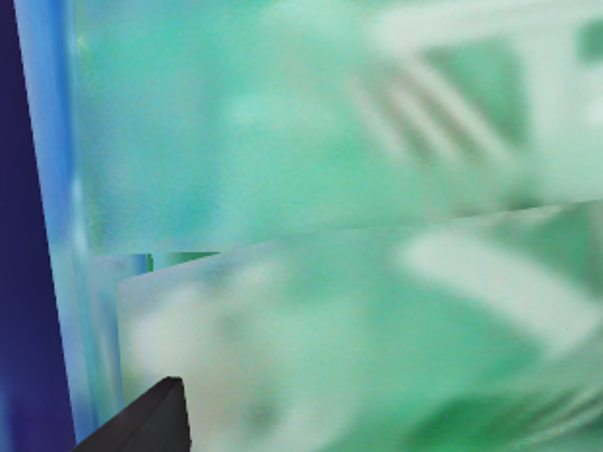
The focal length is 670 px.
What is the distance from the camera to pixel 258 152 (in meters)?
0.098

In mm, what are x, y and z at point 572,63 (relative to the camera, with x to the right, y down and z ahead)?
(36, -21, 86)

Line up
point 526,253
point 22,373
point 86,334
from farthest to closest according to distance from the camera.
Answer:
point 22,373 → point 86,334 → point 526,253

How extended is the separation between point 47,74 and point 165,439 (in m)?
0.058

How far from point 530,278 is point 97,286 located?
0.232 ft

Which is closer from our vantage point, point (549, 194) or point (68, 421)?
point (549, 194)

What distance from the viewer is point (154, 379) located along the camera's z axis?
0.116m

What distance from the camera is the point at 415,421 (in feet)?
0.335

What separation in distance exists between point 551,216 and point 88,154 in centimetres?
7.2

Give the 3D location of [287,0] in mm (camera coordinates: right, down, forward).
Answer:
(-2, -32, 97)

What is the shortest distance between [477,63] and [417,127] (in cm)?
1.1

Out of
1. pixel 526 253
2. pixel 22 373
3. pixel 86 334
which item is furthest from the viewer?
pixel 22 373

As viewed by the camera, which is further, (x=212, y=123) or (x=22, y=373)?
(x=22, y=373)

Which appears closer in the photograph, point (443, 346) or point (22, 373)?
point (443, 346)

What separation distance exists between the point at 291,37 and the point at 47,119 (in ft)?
0.126

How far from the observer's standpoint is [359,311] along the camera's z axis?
9.5 centimetres

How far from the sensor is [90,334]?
112 millimetres

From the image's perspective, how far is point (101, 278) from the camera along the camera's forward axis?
0.117 meters

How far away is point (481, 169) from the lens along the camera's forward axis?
89 mm

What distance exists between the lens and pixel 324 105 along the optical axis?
0.095 meters

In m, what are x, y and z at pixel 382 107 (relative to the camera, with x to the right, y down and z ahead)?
(0.011, -0.016, 0.092)

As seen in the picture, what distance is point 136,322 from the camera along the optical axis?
11.3 centimetres
